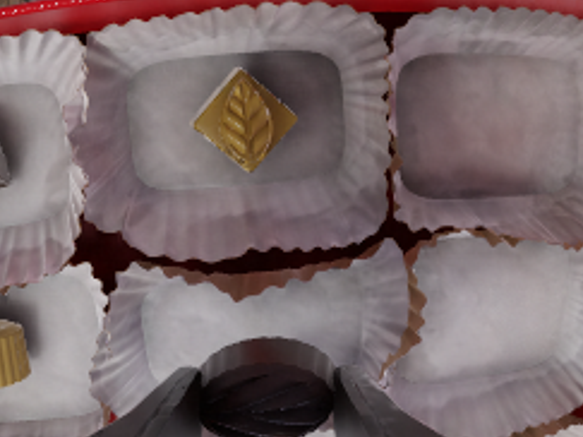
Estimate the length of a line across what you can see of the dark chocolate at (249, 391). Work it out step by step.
Real span ≈ 3.2 cm
Endpoints: (199, 391), (333, 391)
Apparent span = 333 − 199 = 134 px
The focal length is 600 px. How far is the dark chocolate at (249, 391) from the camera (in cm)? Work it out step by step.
Distance from the camera = focal length × real span ÷ apparent span = 600 × 3.2 ÷ 134 = 14.3 cm
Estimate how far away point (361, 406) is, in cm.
11.2
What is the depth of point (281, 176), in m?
0.172
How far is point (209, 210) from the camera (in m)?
0.165
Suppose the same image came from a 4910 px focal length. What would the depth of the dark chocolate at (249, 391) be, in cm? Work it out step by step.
Distance from the camera = focal length × real span ÷ apparent span = 4910 × 3.2 ÷ 134 = 117.3 cm
